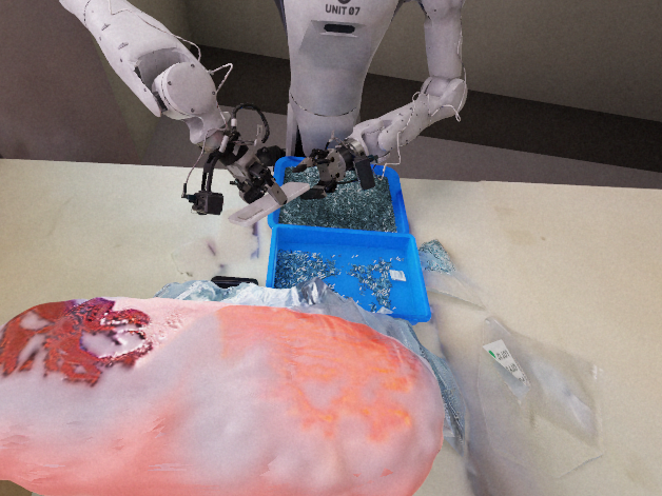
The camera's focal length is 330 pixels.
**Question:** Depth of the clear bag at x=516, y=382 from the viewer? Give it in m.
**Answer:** 0.723 meters

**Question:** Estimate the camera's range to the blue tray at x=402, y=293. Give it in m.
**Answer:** 0.834 meters

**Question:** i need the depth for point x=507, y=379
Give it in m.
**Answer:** 0.725 meters

